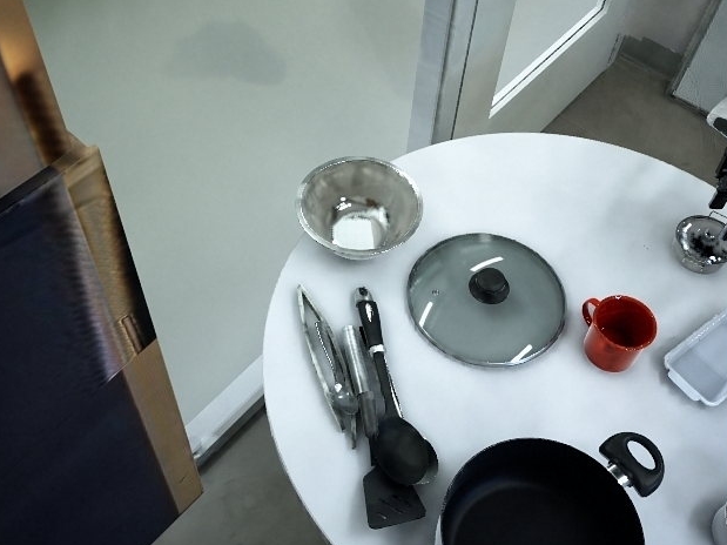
Q: I'd like the distance from the camera to the steel bowl seen at (376, 212). (in feet)
A: Approximately 4.6 ft
Q: Which is nearer in depth, the small low steel pot seen at (699, 267) or the slotted turner seen at (384, 485)?
A: The slotted turner
Q: What is the distance between the camera and the surface at (134, 508) (feet)?
A: Approximately 2.6 ft
Q: The surface at (65, 233) and the surface at (520, 184): which one is nearer to the camera?
A: The surface at (65, 233)
